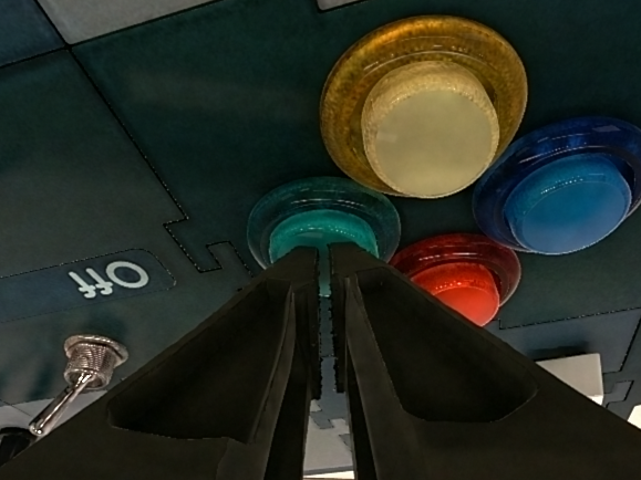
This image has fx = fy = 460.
Prompt: How far does the surface at (86, 103) lie from the point of view of this shot, in centimetres? Answer in JSON.
Response: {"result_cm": 7.7}

Prompt: Tell me the distance from the viewpoint to the surface at (402, 222). [centimetres] Answer in JSON.
Response: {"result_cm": 9.8}

Prompt: Guess how far the surface at (301, 296) is from the lens. [centimetres] Answer in JSON.
Response: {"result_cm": 7.2}

Prompt: Give me the range from the camera to the surface at (340, 157). [centimetres] Answer in JSON.
Response: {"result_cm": 8.1}

Prompt: What's the depth to the surface at (182, 61), in centimetres? Answer in JSON.
Response: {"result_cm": 7.2}

